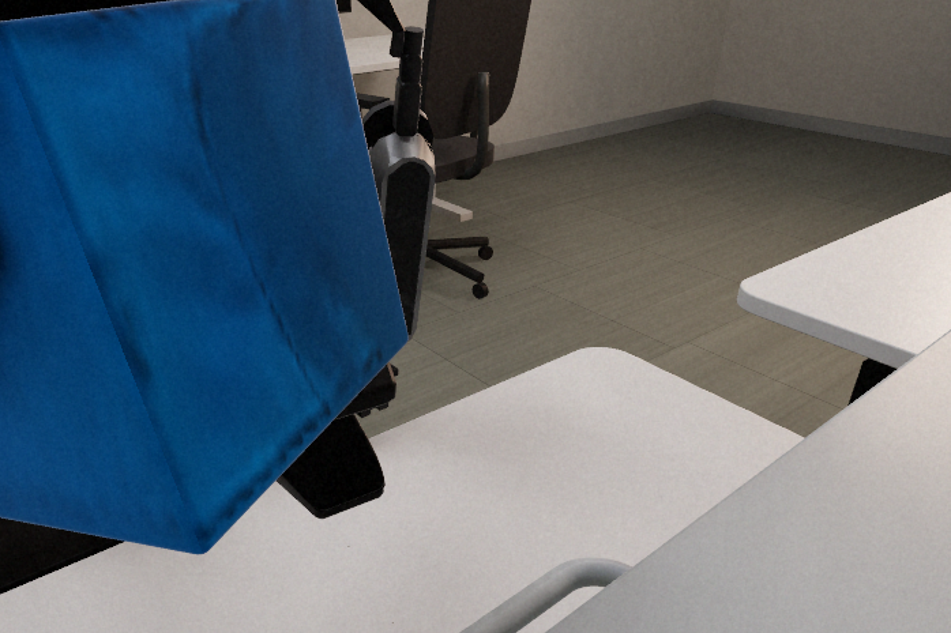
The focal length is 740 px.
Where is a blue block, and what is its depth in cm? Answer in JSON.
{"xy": [154, 411], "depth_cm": 6.5}
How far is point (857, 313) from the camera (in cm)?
88.8
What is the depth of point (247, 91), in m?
0.075
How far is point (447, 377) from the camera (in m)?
2.172
